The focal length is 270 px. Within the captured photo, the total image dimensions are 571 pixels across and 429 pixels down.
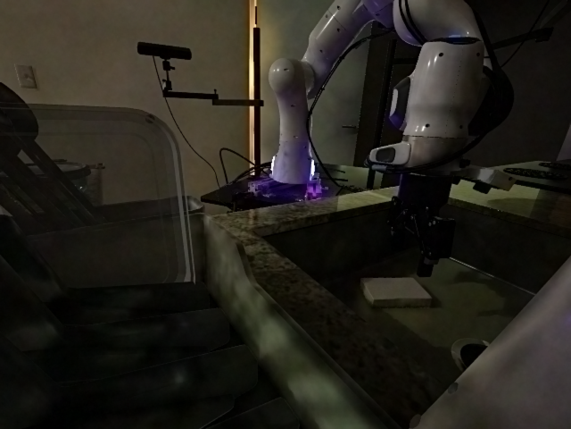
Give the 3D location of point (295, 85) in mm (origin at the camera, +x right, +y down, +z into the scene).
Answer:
(30, -383, 795)

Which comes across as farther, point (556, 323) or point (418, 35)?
point (418, 35)

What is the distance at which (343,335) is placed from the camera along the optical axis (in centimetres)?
22.6

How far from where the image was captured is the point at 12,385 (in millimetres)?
86

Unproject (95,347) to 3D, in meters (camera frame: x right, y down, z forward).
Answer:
(-0.096, 0.067, 0.135)

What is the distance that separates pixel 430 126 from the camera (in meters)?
0.37

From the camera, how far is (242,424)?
11.4 centimetres

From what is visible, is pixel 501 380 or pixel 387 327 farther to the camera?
pixel 387 327

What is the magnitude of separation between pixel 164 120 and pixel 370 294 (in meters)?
1.92

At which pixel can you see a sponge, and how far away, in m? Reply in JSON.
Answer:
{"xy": [402, 290], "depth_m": 0.514}

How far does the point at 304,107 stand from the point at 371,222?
18.34 inches

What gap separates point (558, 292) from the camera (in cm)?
6.5

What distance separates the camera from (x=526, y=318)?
0.235 ft

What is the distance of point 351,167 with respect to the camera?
1664mm

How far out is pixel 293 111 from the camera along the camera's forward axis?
2.812 feet

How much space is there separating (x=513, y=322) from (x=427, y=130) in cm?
35.9

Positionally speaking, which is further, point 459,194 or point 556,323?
point 459,194

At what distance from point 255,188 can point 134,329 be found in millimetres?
813
